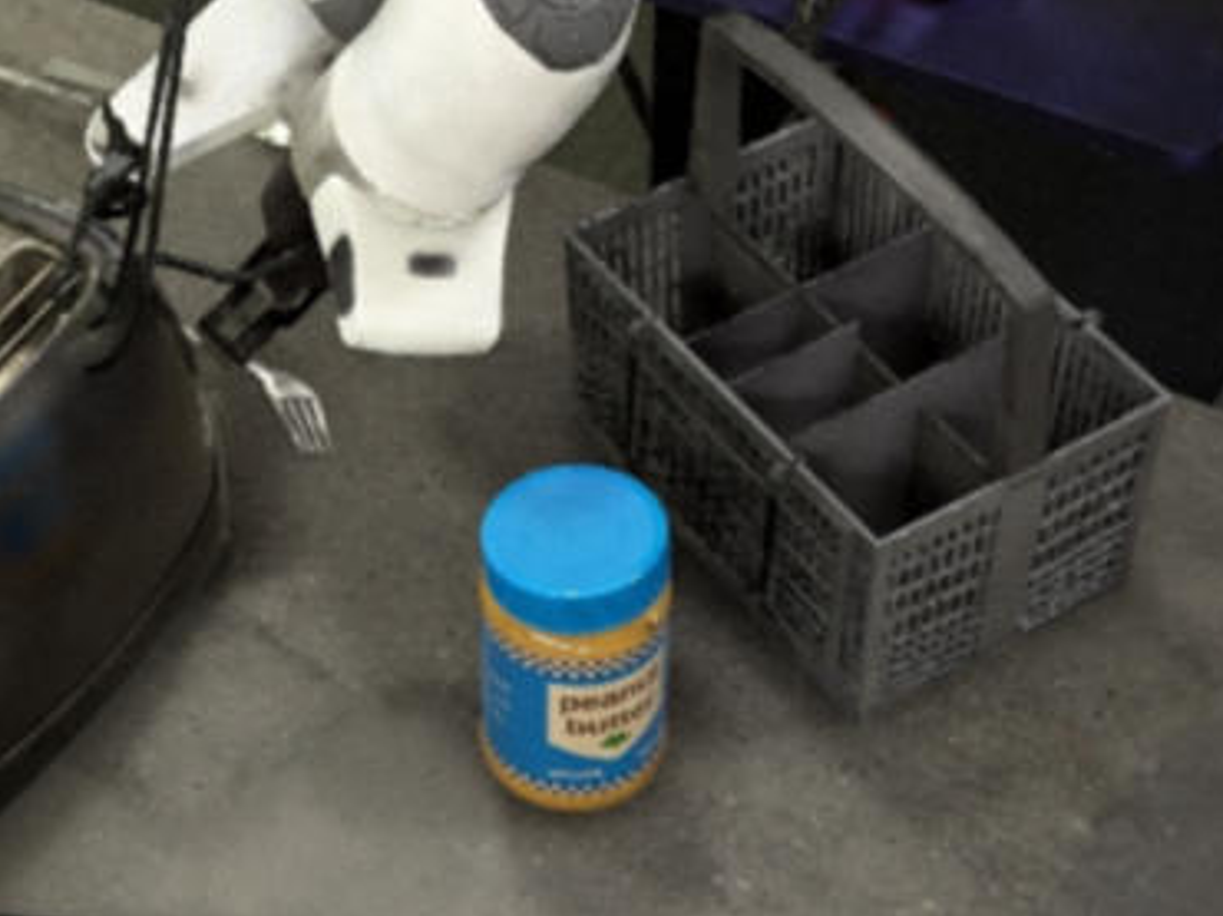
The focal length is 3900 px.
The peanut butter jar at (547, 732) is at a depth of 1.5 m.
